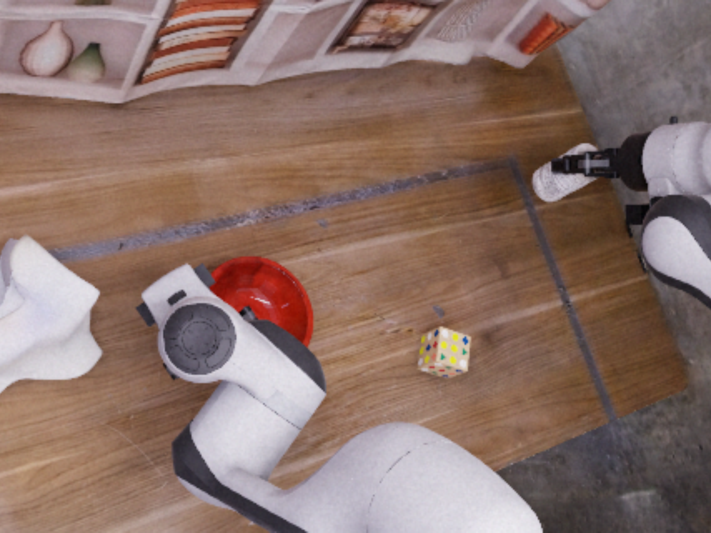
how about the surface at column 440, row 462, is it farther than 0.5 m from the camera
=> Yep
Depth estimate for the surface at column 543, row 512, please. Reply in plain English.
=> The distance between the camera and the surface at column 543, row 512 comes out to 2.06 m.
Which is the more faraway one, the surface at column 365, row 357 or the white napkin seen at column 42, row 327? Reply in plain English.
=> Out of the surface at column 365, row 357 and the white napkin seen at column 42, row 327, the one further from the camera is the surface at column 365, row 357.
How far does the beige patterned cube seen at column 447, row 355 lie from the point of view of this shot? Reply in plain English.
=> The depth at the beige patterned cube seen at column 447, row 355 is 1.36 m.
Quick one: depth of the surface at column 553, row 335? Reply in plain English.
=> The distance from the camera to the surface at column 553, row 335 is 1.54 m.
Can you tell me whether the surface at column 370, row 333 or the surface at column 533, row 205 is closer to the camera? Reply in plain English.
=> The surface at column 370, row 333 and the surface at column 533, row 205 differ in depth, and the closer of them is the surface at column 370, row 333.
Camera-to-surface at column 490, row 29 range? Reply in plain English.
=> In camera coordinates, the surface at column 490, row 29 has a depth of 1.56 m.
